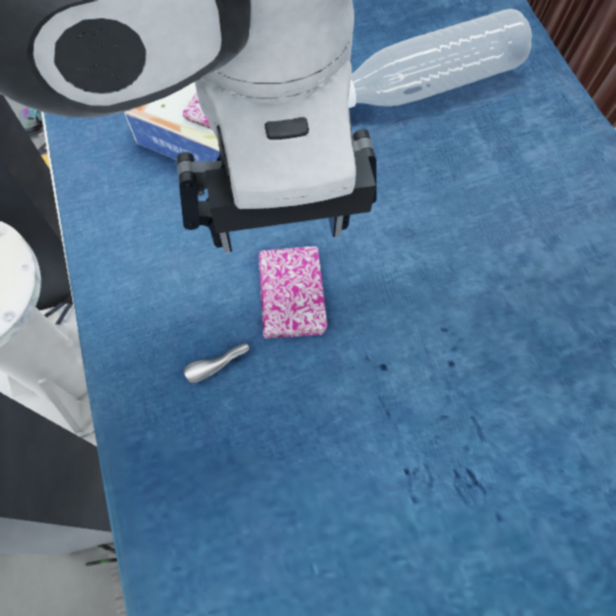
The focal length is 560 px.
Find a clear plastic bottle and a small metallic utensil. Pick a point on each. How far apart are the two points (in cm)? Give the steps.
Clear plastic bottle: at (463, 48), depth ≈ 59.8 cm
Small metallic utensil: at (194, 368), depth ≈ 50.5 cm
Offset in the image plane ≈ 42.3 cm
Depth offset = 59.8 - 50.5 = 9.3 cm
Distance = √(offset in the image plane² + depth offset²) = √(42.3² + 9.3²) = 43.3 cm
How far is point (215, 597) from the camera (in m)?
0.436
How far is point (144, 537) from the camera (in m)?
0.452
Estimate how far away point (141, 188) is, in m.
0.587
